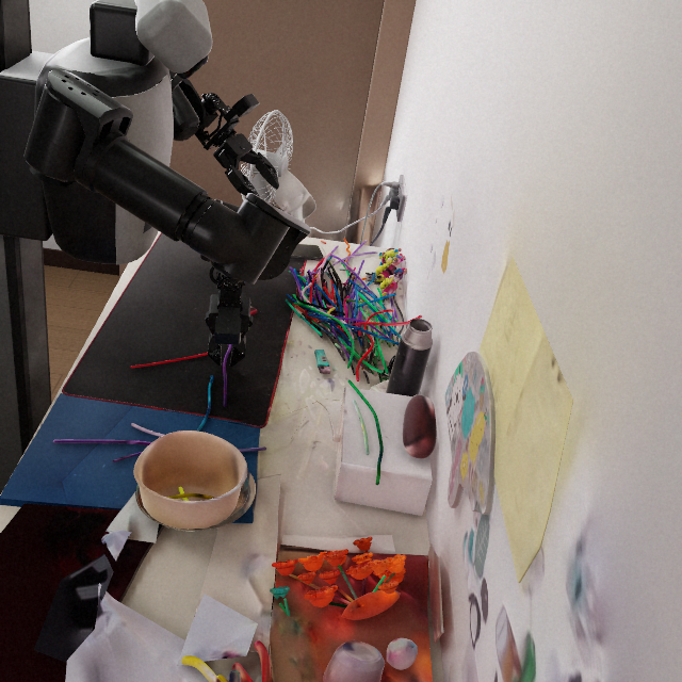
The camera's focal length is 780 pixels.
quick q: the beige basin @ (167, 467) under 3 metres from the cam?
[1] Yes
[2] No
-> 1
Which one's nearer, the blue mat @ (35, 474) or the small whitish ball @ (401, 654)?
[1] the small whitish ball
[2] the blue mat
-> 1
Which sits in front relative to the camera, the white paper @ (226, 633) or pixel (162, 450)?
[1] the white paper @ (226, 633)
[2] pixel (162, 450)
-> 1
In terms of depth, which comes first from the camera: the pipe cleaners @ (347, 266) or the white box @ (406, 480)?
[1] the pipe cleaners
[2] the white box
-> 2
Quick check: how far is the small whitish ball @ (401, 654) from pixel (171, 507)?
[1] 0.21 metres
[2] 0.39 metres
-> 2
Which object, the orange pipe cleaner flowers @ (393, 575) or pixel (31, 229), has more distance to the camera?
[1] the orange pipe cleaner flowers @ (393, 575)
[2] pixel (31, 229)
-> 2
